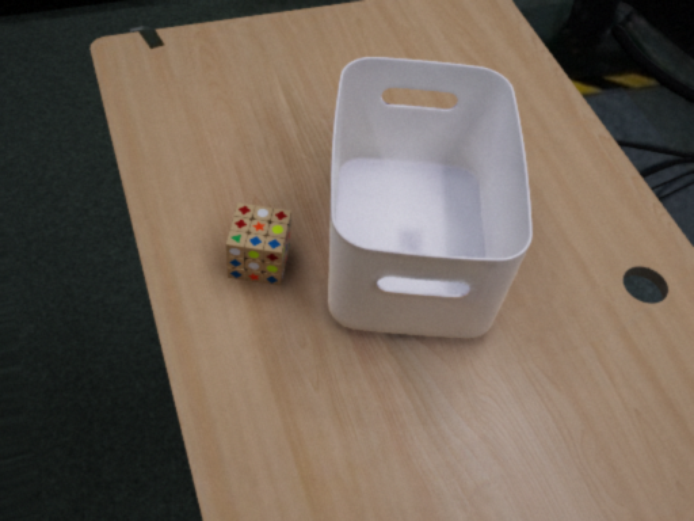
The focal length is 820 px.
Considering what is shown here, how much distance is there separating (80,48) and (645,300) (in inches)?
58.13

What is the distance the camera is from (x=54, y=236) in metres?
1.706

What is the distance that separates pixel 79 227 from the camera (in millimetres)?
1727

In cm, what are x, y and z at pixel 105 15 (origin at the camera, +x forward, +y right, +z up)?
(216.0, -63.4, 64.1)

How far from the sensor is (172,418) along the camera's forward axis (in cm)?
148.0

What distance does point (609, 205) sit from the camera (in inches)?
38.10

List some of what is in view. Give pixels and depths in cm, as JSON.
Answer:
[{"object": "wooden puzzle cube", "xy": [255, 261], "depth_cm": 83.1}, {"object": "white plastic bin", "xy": [433, 270], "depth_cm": 72.5}]

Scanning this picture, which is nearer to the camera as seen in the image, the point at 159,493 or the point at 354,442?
the point at 354,442

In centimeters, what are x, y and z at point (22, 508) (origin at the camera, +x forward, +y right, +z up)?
(136.1, -53.6, -40.8)

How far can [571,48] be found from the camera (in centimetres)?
222.0

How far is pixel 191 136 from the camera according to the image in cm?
98.2

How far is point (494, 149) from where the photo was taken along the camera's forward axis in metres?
0.908

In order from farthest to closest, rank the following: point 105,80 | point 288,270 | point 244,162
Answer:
point 105,80 → point 244,162 → point 288,270

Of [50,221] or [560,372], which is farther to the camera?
[50,221]

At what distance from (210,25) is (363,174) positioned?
0.336m

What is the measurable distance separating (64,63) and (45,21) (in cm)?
17.9

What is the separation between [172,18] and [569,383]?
169.9 cm

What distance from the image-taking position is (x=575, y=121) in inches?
41.46
